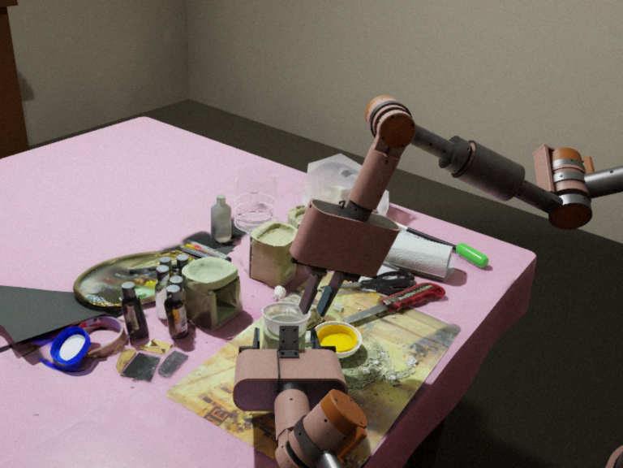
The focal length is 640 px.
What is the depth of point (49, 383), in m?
0.942
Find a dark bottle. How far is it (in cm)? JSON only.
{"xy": [139, 318], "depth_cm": 103.4}
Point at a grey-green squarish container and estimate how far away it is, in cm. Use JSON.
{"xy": [215, 282], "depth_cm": 104.9}
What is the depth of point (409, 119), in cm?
84.8
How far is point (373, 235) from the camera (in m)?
0.906
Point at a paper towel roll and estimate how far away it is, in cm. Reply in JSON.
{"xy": [423, 251], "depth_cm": 124.9}
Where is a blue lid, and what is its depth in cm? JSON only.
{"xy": [71, 351], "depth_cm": 98.7}
